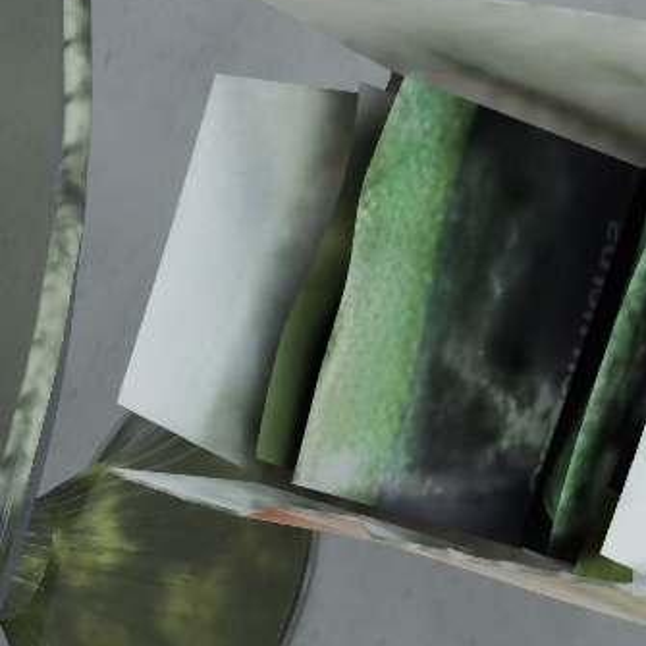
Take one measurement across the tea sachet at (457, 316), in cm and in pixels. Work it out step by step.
Actual size: about 6.2 cm
Edges: (395, 512), (520, 121)
Apparent size = sqrt((520 - 395)^2 + (512 - 121)^2) = 410 px
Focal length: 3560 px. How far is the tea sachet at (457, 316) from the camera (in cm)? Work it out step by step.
Depth = focal length * actual size / apparent size = 3560 * 6.2 / 410 = 53.8 cm
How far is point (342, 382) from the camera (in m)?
0.529
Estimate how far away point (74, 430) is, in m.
0.840
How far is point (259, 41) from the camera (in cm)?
82.5
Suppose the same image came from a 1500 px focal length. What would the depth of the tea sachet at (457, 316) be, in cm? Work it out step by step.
Depth = focal length * actual size / apparent size = 1500 * 6.2 / 410 = 22.7 cm
